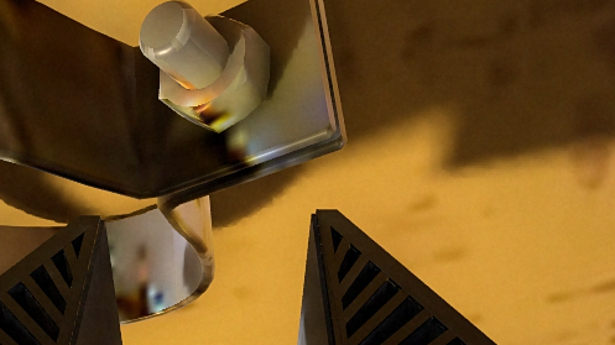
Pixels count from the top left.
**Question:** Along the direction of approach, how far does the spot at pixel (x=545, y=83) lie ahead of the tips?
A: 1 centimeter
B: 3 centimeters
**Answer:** B

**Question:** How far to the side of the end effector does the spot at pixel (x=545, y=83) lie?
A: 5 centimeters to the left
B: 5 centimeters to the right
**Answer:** B

